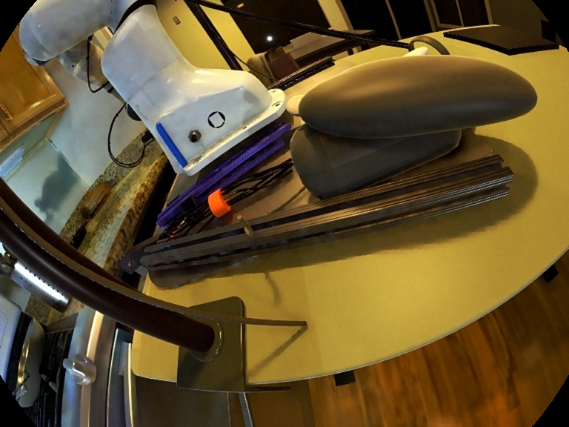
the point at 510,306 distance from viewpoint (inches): 21.6
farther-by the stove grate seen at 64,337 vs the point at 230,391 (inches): 4.2
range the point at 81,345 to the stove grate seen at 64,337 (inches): 5.4
